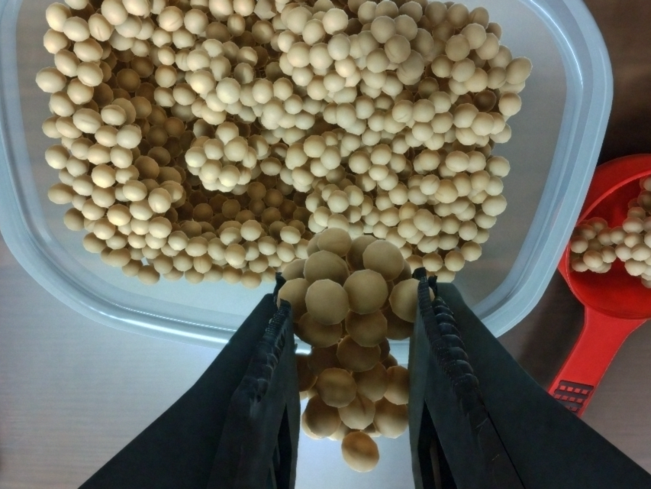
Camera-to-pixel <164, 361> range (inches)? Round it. 10 inches
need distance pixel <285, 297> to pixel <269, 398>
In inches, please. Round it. 1 inch
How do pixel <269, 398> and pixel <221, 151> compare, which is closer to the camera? pixel <269, 398>
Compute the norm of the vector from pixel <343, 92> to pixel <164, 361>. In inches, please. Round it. 7 inches
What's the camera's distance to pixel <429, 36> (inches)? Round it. 6 inches
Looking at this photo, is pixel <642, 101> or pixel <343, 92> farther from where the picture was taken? pixel <642, 101>
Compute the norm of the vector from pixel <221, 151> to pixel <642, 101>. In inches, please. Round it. 6 inches
